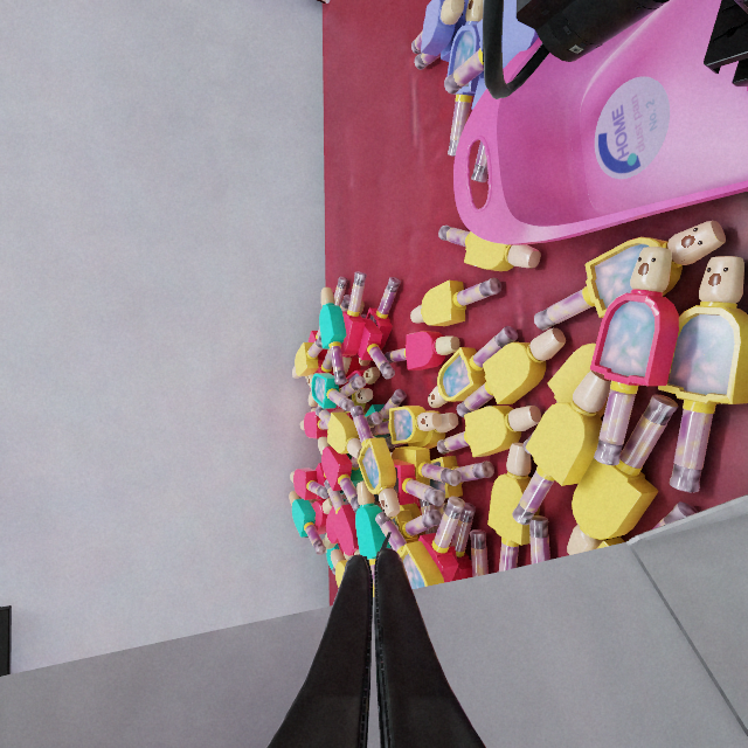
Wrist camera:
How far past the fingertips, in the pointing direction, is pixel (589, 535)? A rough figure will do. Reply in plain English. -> Depth-wise, along the approach, pixel (589, 535) lies in front of the fingers by 26 cm.
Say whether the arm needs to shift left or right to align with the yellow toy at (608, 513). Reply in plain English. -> The side of the gripper that the yellow toy at (608, 513) is on is the right.
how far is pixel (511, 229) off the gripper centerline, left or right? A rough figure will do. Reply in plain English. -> Lining my fingers up with pixel (511, 229) takes a sideways move of 14 cm right.
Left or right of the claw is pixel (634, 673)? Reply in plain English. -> Horizontally, pixel (634, 673) is offset from the gripper to the right.
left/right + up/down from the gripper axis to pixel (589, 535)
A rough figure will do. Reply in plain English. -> The in-plane displacement from the gripper axis to pixel (589, 535) amounts to 21 cm right and 29 cm down.
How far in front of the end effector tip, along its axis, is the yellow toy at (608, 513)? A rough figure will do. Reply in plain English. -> Looking down the gripper's axis, the fingertips are behind the yellow toy at (608, 513) by 25 cm.
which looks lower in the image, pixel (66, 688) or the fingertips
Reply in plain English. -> Pixel (66, 688) is lower in the image.
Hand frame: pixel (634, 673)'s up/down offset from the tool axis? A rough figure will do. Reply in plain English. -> In the wrist view, the vertical jog that puts the tool tip in line with pixel (634, 673) is 12 cm down.
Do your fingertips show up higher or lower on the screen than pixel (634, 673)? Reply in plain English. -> The fingertips are higher in the image.
